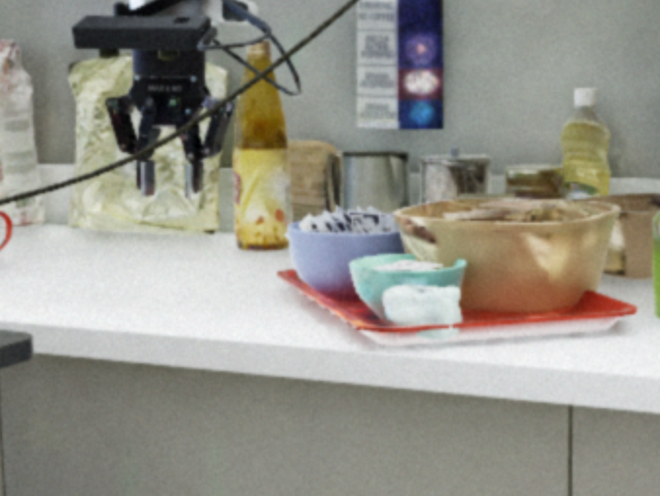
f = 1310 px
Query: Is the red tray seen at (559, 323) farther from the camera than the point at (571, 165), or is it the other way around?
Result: point at (571, 165)
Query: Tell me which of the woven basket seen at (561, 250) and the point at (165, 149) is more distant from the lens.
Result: point at (165, 149)
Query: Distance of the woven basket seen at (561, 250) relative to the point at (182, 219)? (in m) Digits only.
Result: 0.79
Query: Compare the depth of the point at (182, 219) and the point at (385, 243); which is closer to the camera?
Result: point at (385, 243)
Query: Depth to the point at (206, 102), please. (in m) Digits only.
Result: 1.34
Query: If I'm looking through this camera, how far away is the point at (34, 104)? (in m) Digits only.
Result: 2.08
